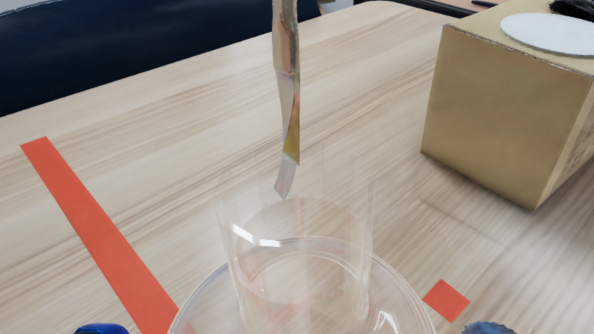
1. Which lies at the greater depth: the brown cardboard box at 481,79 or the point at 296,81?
the brown cardboard box at 481,79
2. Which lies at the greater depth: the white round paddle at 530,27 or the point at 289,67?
the white round paddle at 530,27
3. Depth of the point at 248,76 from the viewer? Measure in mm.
445 millimetres
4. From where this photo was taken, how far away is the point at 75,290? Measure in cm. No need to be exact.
24 centimetres
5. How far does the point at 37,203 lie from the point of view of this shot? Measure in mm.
298 millimetres
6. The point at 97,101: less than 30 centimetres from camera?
no
